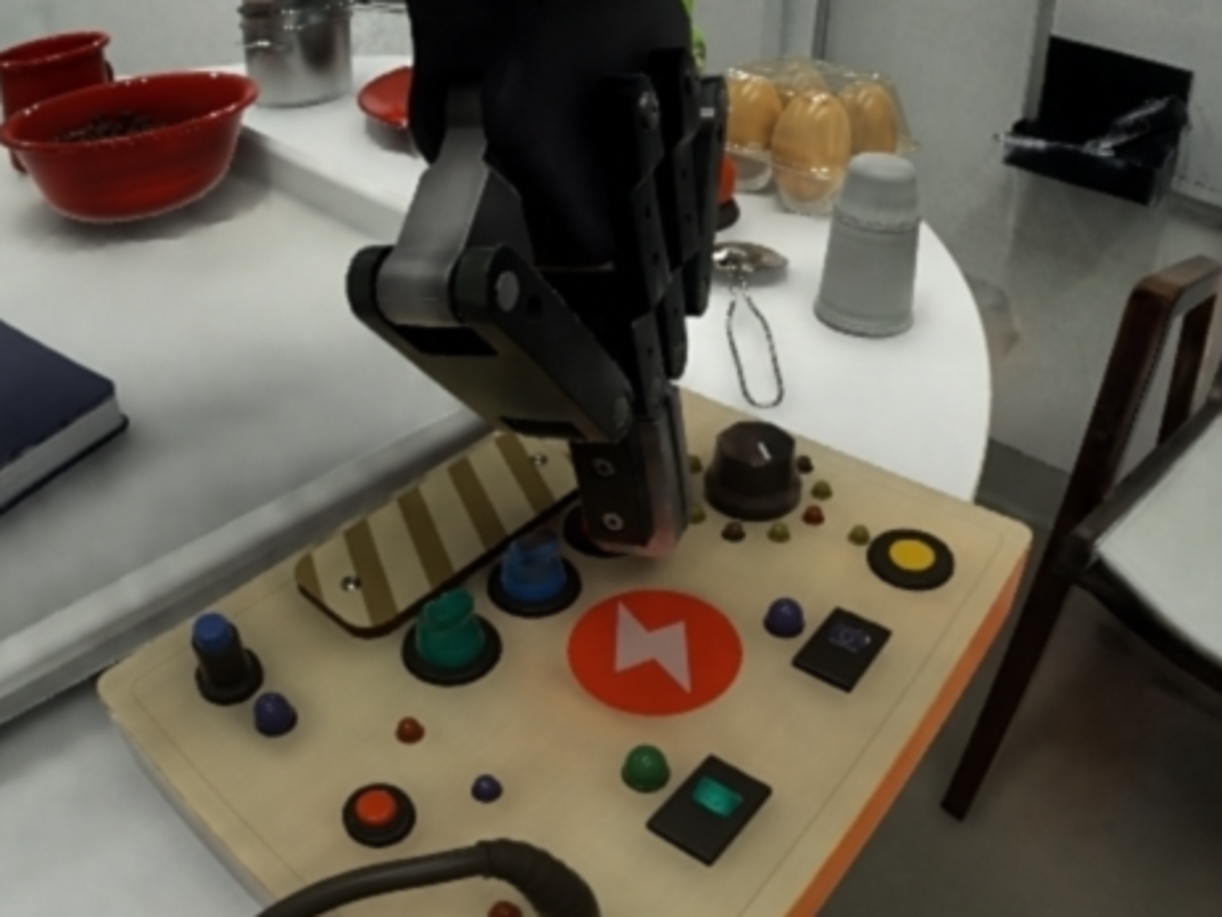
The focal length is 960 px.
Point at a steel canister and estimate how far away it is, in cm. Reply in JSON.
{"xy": [277, 59], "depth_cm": 66.0}
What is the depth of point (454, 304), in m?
0.129
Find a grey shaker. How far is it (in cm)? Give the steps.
Pixel: (870, 225)
Endpoints: (862, 337), (876, 153)
Size in pixels = √((876 − 862)² + (337 − 153)²) = 185 px
Actual size ≈ 7.8 cm
Distance = focal length × actual size / size in pixels = 960 × 7.8 / 185 = 40.5 cm
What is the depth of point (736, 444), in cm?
25.1
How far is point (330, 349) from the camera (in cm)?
36.0
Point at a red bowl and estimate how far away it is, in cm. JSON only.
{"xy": [130, 180], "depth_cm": 43.2}
